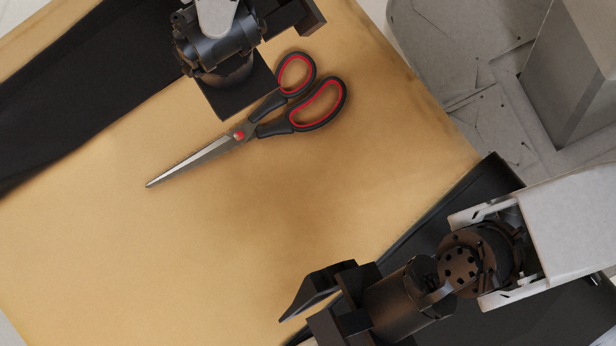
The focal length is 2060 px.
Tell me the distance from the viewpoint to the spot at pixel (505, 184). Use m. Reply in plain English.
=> The spot at pixel (505, 184) is at a depth of 2.14 meters.
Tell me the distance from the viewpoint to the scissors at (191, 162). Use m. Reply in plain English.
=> The scissors at (191, 162) is at a depth of 2.14 meters.
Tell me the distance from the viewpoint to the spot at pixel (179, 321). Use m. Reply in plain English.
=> The spot at pixel (179, 321) is at a depth of 2.12 meters.
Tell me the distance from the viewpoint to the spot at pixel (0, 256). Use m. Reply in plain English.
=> The spot at pixel (0, 256) is at a depth of 2.13 meters.
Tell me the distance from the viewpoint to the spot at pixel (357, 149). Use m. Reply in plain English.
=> The spot at pixel (357, 149) is at a depth of 2.15 meters.
